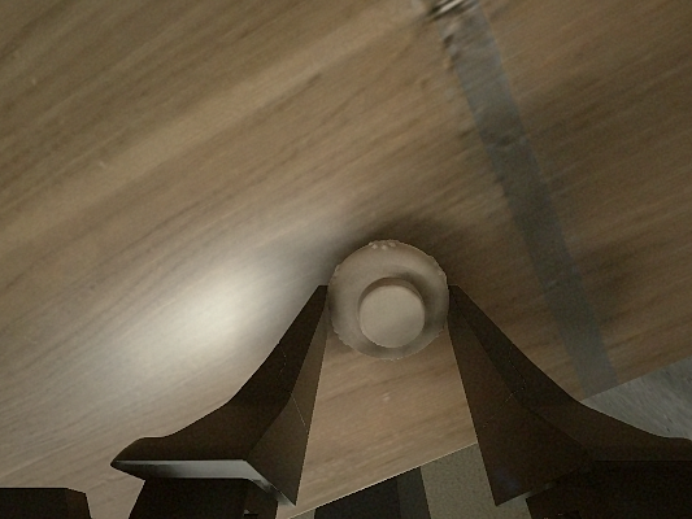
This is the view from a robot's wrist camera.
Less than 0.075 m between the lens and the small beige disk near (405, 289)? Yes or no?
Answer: No.
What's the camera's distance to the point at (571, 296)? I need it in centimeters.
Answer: 14 cm.
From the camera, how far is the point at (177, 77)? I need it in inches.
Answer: 5 in.
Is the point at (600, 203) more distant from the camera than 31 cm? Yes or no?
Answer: No.
